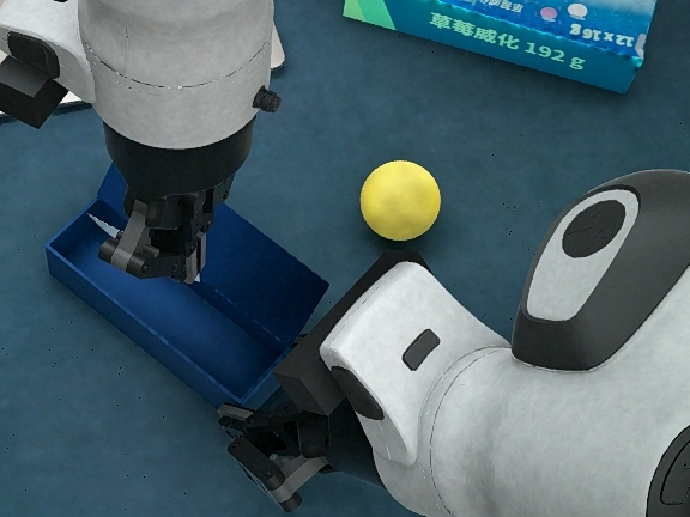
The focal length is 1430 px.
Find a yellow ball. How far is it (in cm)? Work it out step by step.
Location: (409, 214)
Edge pixels: (372, 172), (428, 228)
Size in the image = √((428 - 372)² + (228 - 172)²) = 79 px
Real size ≈ 5.0 cm
Distance from the camera = focal length × real size / size in the image = 1430 × 5.0 / 79 = 90.5 cm
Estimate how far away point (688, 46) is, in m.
1.030
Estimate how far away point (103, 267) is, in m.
0.917
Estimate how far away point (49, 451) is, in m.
0.850
